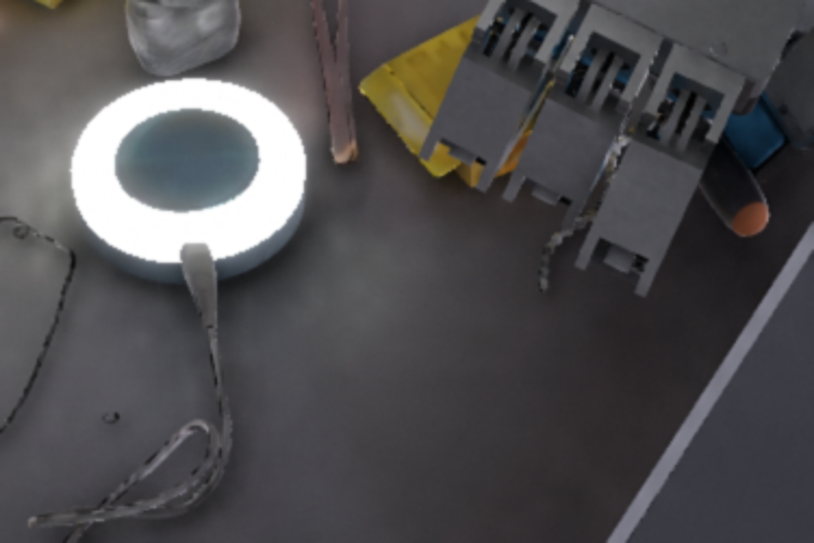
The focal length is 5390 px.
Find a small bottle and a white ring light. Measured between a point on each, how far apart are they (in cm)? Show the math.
Small bottle: at (146, 16), depth ≈ 196.9 cm
White ring light: at (229, 163), depth ≈ 192.8 cm
Gap in the image plane ≈ 6.1 cm
Depth gap = 196.9 - 192.8 = 4.1 cm
Straight-line distance = √(gap in the image plane² + depth gap²) = √(6.1² + 4.1²) = 7.3 cm
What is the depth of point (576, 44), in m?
1.787
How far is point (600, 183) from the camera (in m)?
1.941
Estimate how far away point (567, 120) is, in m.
1.802
